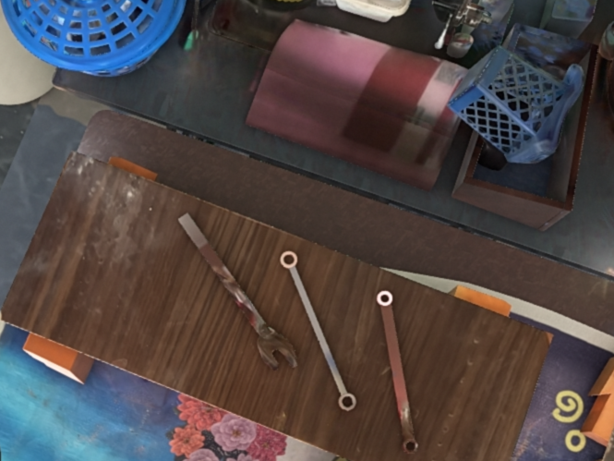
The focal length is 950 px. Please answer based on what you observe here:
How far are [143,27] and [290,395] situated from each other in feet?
1.59

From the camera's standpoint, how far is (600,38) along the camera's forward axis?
1.31m

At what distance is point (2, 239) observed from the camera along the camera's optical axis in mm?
1992

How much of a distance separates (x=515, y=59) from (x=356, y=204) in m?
0.26

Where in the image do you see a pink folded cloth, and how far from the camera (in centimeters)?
(307, 79), 123.6 centimeters

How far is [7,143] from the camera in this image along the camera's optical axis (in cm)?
204.0

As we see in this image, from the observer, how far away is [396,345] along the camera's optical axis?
41.62 inches

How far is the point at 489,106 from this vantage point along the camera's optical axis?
1.16 metres

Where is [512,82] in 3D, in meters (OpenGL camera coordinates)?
(0.240, 0.172, -1.159)

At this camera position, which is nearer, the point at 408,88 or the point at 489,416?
the point at 489,416

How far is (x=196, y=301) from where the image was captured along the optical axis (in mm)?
1061

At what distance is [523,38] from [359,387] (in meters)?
0.50

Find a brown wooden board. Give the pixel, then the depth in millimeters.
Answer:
[126,238], 1073 millimeters

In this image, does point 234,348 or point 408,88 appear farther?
point 408,88

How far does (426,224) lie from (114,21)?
461 millimetres

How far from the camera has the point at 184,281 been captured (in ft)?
3.50

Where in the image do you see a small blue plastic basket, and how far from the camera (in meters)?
[484,71], 1.109 meters

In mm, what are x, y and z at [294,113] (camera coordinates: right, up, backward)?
(-17, 150, -1235)

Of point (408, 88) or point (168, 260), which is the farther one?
point (408, 88)

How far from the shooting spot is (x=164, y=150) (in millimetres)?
1236
